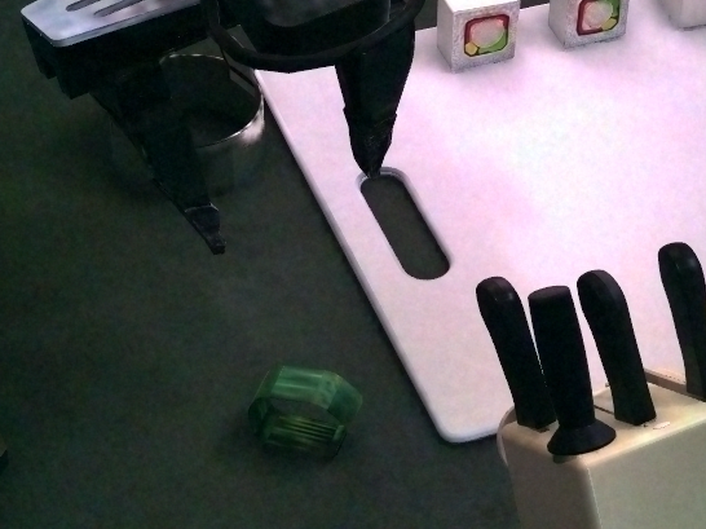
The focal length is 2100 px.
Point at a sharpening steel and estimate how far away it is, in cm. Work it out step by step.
Pixel: (579, 437)
Edge pixels: (561, 285), (583, 453)
Apparent span = √((583 − 561)² + (453 − 285)²) = 169 px
Real span ≈ 5.8 cm
Distance from the camera = focal length × real span ÷ apparent span = 2100 × 5.8 ÷ 169 = 72.1 cm
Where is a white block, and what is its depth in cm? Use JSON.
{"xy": [603, 3], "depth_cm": 108.5}
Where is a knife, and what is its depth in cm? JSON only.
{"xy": [683, 300], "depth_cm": 73.5}
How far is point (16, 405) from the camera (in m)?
0.899
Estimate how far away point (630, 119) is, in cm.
105.6
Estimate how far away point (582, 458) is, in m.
0.712
